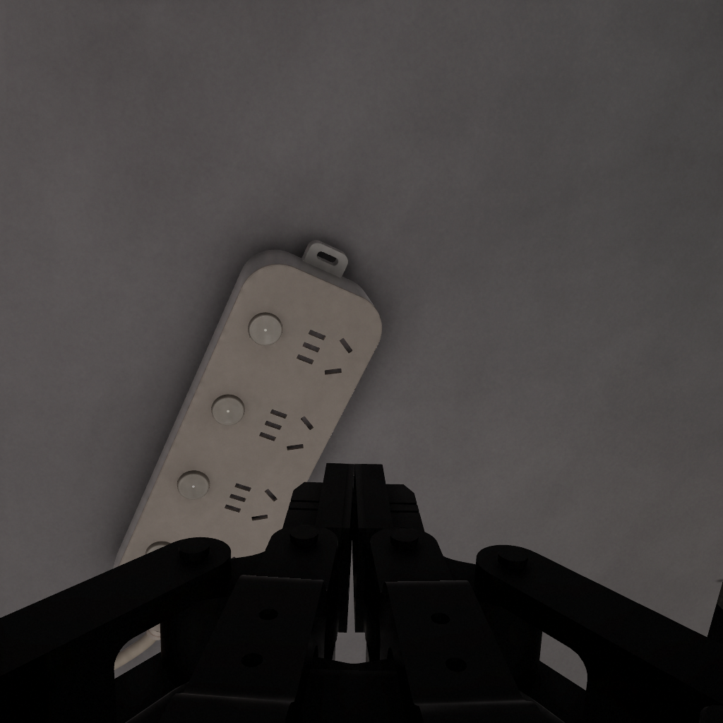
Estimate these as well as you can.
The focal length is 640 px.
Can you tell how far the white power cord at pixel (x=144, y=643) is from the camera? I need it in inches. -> Roughly 13.8 in from the viewpoint.
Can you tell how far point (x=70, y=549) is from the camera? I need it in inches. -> Roughly 13.6 in from the viewpoint.
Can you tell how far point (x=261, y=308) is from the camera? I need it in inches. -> Roughly 11.0 in from the viewpoint.
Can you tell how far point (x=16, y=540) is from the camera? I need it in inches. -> Roughly 13.3 in from the viewpoint.
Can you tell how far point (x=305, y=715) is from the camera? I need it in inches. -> Roughly 2.9 in from the viewpoint.
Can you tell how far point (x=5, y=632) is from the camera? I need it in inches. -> Roughly 3.4 in from the viewpoint.
